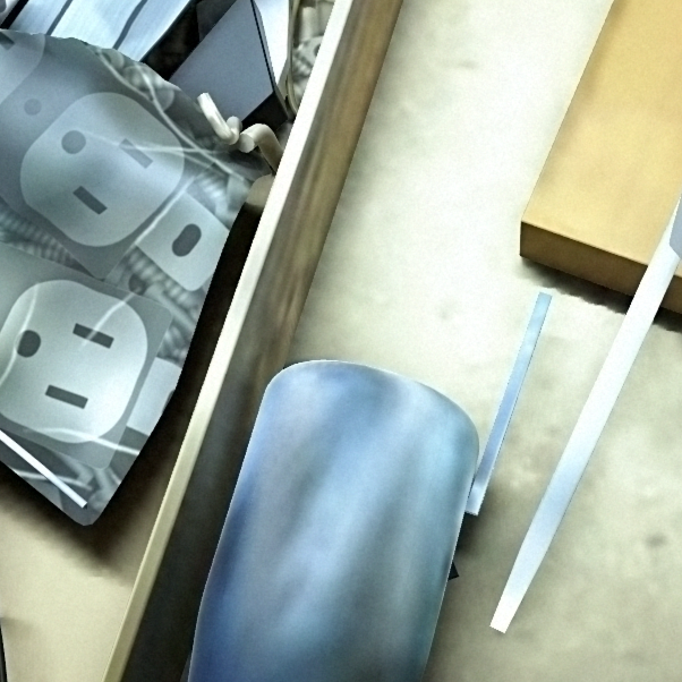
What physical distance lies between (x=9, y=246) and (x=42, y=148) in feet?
0.067

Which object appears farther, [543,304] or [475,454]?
[543,304]

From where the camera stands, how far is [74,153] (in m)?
0.276

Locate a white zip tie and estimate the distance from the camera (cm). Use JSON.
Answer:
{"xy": [634, 326], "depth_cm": 27.1}

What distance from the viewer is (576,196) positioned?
0.924ft

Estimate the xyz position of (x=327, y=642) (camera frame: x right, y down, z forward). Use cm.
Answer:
(-0.2, 4.9, 23.2)

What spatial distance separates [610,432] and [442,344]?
38 mm

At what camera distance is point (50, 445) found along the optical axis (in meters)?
0.265

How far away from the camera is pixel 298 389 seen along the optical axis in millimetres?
249

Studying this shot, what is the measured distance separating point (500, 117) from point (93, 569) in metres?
0.130

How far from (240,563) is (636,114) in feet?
0.400

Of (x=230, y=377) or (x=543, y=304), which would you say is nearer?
(x=230, y=377)

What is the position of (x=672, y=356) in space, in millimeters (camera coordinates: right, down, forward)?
(67, 3, 287)

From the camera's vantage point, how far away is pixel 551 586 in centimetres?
27.4

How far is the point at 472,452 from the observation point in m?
0.256

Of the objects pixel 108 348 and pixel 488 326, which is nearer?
pixel 108 348

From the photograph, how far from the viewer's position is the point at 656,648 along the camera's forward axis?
0.878 ft

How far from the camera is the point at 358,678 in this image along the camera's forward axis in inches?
9.20
